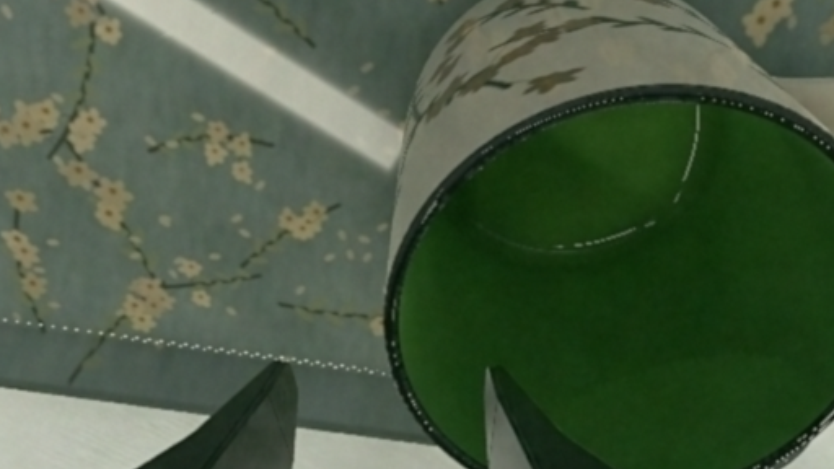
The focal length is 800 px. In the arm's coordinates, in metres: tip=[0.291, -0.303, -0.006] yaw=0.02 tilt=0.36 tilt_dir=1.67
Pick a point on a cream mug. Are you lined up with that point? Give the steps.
Cream mug: pixel (649, 225)
Where the gripper would land: (386, 301)
Gap right in the picture ≈ 0.079 m
Gap up in the picture ≈ -0.041 m, ignoring height (the point only appears above the landing spot because of the viewpoint)
Picture right, in the arm's axes = (cos(yaw), sin(yaw)) = (cos(0.02), sin(0.02)) = (1.000, 0.020)
Picture up, in the arm's axes = (-sin(yaw), cos(yaw)) = (-0.020, 1.000)
Move = gap right · picture right + gap up · picture up = 0.079 · (1.000, 0.020) + (-0.041) · (-0.020, 1.000) = (0.080, -0.039) m
Target = tip + move = (0.291, -0.303) + (0.080, -0.039) = (0.371, -0.342) m
Distance to move = √(0.080² + (-0.039)²) = 0.089 m
Lined up (within 0.02 m)? 0.089 ≥ 0.02, so no
